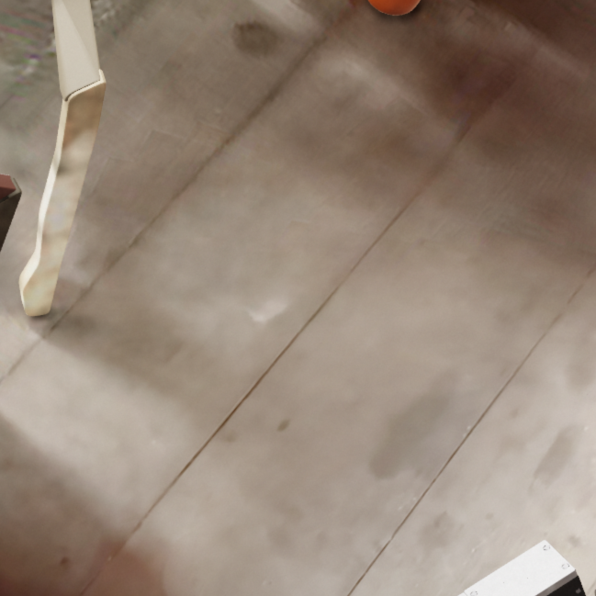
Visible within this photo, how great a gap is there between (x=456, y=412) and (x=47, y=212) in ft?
1.500

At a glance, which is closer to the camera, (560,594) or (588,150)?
(560,594)

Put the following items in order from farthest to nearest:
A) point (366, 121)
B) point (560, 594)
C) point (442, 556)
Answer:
point (366, 121)
point (442, 556)
point (560, 594)

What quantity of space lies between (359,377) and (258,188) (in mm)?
238

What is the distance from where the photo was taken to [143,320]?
7.489 feet

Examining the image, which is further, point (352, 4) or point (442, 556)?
point (352, 4)

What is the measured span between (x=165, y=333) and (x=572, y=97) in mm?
578

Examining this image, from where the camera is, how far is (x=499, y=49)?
260.2cm

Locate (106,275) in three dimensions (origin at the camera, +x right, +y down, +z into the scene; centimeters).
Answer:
(-18.5, -2.2, 230.4)

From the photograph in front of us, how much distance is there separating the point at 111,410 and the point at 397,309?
322mm

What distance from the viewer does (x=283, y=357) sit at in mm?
2295

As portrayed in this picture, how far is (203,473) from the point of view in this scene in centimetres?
219.8

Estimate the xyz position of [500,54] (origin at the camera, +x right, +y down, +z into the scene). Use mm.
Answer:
(219, -264, 2597)

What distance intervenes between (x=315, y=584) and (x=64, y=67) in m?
0.521

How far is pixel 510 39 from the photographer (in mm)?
2614

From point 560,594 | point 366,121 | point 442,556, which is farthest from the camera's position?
point 366,121

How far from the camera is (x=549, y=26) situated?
264.0cm

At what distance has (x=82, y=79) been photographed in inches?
78.67

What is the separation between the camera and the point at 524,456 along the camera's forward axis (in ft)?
7.518

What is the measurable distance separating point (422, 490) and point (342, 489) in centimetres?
7.8

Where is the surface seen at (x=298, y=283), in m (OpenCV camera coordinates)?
(0.001, -0.014, 2.352)

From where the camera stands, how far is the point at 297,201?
241.2 cm
